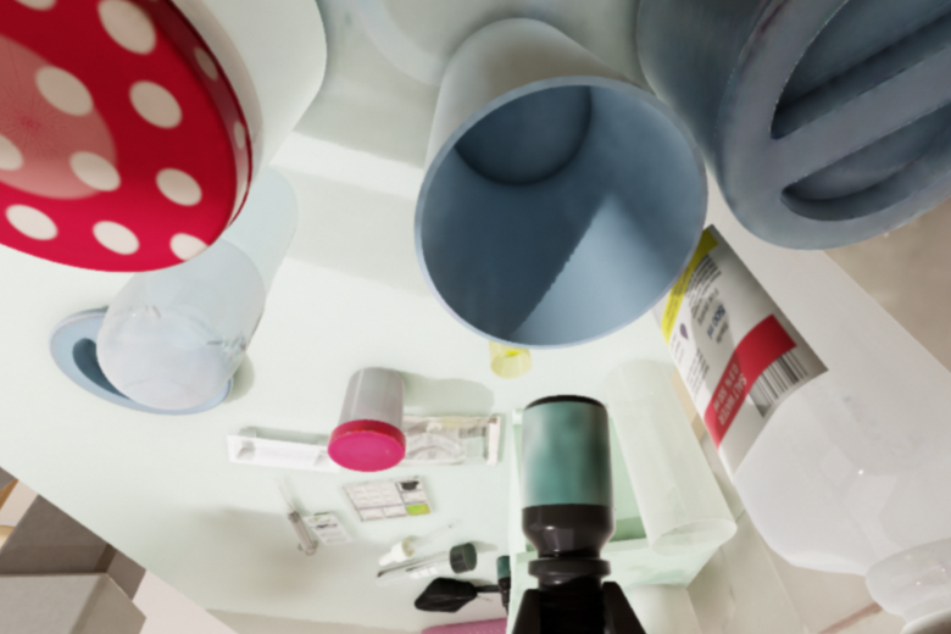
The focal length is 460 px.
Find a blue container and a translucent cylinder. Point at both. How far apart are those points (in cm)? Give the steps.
Blue container: pixel (546, 224), depth ~ 21.5 cm
Translucent cylinder: pixel (644, 409), depth ~ 31.8 cm
Offset in the image plane ~ 12.2 cm
Depth offset = 31.8 - 21.5 = 10.3 cm
Total distance = sqrt(offset in the image plane**2 + depth offset**2) = sqrt(12.2**2 + 10.3**2) = 16.0 cm
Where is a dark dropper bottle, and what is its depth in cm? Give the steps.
Pixel: (573, 582)
Edge pixels: (530, 560), (608, 560)
Apparent size = 608 - 530 = 78 px
True size ~ 1.8 cm
Depth = focal length * true size / apparent size = 460 * 1.8 / 78 = 10.6 cm
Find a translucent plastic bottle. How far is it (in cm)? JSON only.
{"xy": [772, 388], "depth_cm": 15.2}
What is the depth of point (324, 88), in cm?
20.1
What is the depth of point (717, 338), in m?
0.183
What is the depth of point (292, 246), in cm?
25.2
